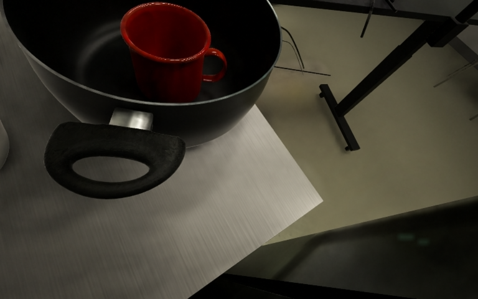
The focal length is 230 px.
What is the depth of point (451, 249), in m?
0.106
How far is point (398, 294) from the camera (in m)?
0.104
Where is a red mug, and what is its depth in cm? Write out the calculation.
Location: (165, 75)
Edges: (134, 70), (208, 28)
Size in the image = √((208 − 134)² + (70 − 28)²) = 85 px
True size ≈ 9.4 cm
Distance = focal length × true size / size in the image = 230 × 9.4 / 85 = 25.4 cm
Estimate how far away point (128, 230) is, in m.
0.219
